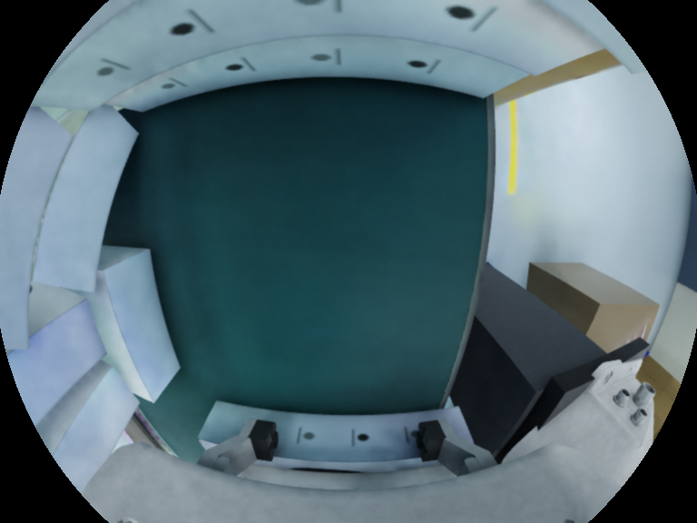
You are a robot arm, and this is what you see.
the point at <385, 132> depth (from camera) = 8.4 cm
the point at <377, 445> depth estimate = 10.7 cm
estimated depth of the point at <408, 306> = 10.6 cm
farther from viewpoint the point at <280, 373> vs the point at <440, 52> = the point at <280, 373>
